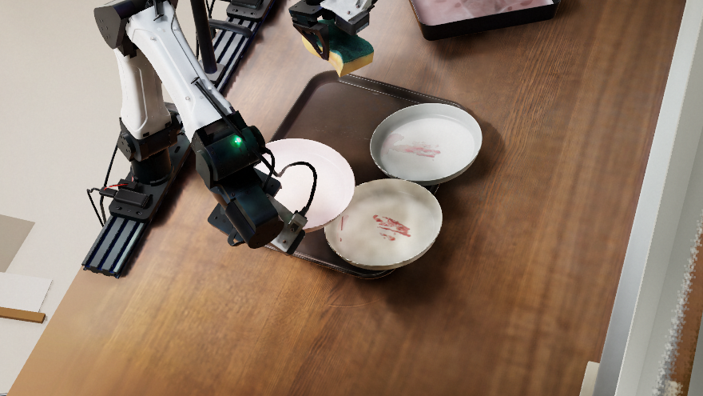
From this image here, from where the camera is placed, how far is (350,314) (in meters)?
1.903

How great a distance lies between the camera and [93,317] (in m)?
1.914

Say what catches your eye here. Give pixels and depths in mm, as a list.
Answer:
- white plate [385,210]: 2019 mm
- pale blue grey plate [423,153]: 2098 mm

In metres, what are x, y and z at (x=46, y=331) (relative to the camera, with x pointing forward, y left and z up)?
(1.899, 0.455, -0.199)

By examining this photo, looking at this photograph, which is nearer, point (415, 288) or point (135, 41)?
point (135, 41)

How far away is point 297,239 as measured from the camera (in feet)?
5.897

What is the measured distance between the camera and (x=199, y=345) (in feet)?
6.148

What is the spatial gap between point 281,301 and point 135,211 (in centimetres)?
28.6

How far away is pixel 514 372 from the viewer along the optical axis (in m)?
1.826

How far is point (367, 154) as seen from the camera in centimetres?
211.5

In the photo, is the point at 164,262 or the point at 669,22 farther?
the point at 669,22

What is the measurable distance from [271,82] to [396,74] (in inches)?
8.72

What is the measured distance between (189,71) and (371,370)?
0.508 meters

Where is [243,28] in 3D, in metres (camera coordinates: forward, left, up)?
(2.288, 0.194, 0.304)

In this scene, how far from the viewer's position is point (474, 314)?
189.6 cm

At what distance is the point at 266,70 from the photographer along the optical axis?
2.264m

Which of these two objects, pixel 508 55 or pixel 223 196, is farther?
pixel 508 55

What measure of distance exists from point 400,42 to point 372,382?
2.384 ft
